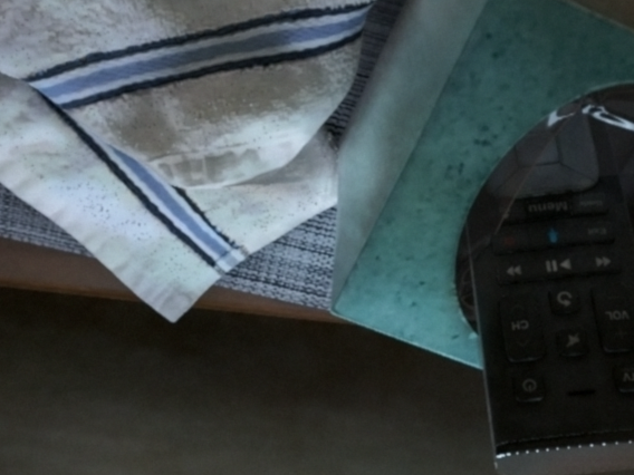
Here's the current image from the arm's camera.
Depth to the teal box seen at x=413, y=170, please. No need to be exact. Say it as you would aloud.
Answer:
eleven inches
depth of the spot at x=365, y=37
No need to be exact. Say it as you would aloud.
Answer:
fifteen inches
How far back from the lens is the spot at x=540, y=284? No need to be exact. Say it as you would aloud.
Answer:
eleven inches
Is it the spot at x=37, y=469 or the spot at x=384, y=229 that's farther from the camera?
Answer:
the spot at x=37, y=469
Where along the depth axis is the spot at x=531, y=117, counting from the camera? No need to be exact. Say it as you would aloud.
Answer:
ten inches
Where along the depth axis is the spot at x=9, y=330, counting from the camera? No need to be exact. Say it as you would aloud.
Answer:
twenty-two inches
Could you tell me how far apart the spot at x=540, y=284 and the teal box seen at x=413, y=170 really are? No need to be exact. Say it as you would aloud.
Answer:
two inches
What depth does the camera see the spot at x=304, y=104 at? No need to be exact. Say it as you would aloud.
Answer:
fourteen inches
